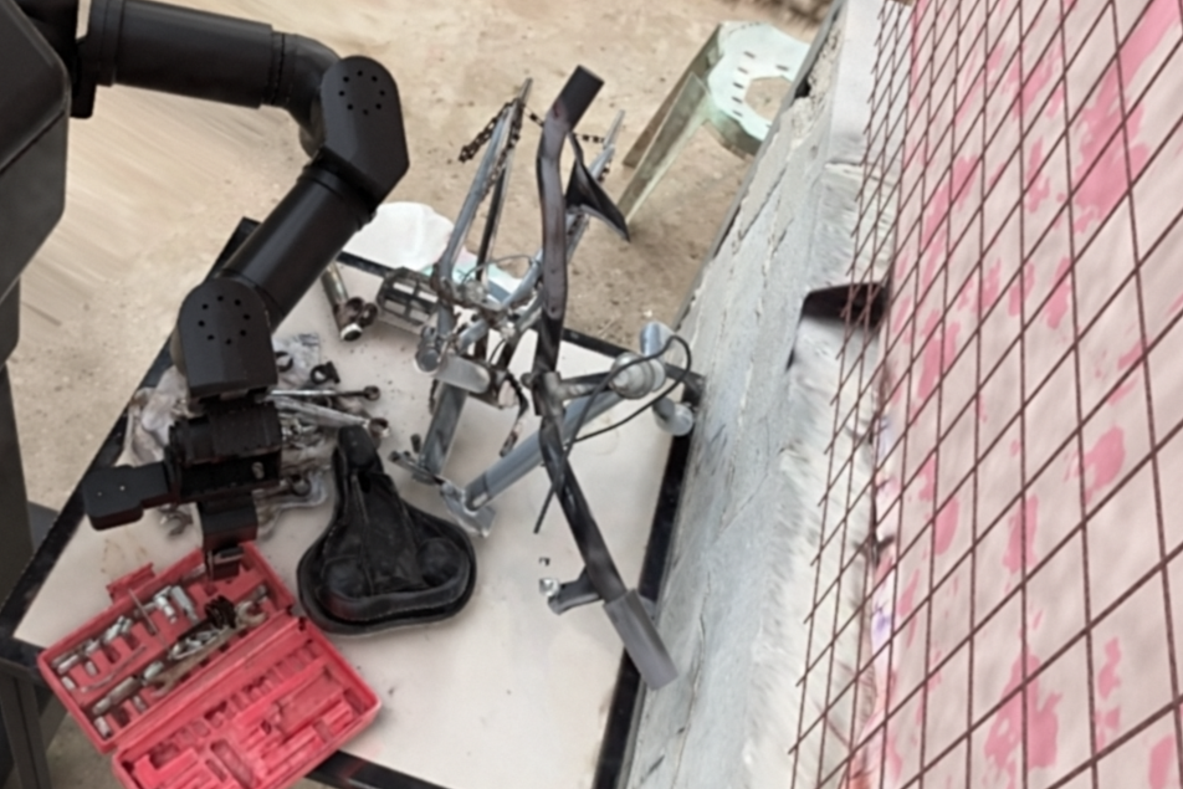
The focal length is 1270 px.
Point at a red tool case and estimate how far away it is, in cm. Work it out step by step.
Position in the image: (259, 715)
Edge pixels: (119, 749), (291, 612)
Apparent size = sqrt((291 - 119)**2 + (749 - 612)**2) = 220 px
Actual size ~ 21.3 cm
Distance = focal length * actual size / apparent size = 1270 * 21.3 / 220 = 123.0 cm
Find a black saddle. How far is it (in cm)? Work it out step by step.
Position in the image: (416, 569)
Edge pixels: (328, 524), (476, 568)
Apparent size = sqrt((476 - 328)**2 + (568 - 524)**2) = 154 px
Actual size ~ 17.3 cm
Distance = focal length * actual size / apparent size = 1270 * 17.3 / 154 = 142.7 cm
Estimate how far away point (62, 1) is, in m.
1.12
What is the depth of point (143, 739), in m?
1.23
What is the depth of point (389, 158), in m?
1.19
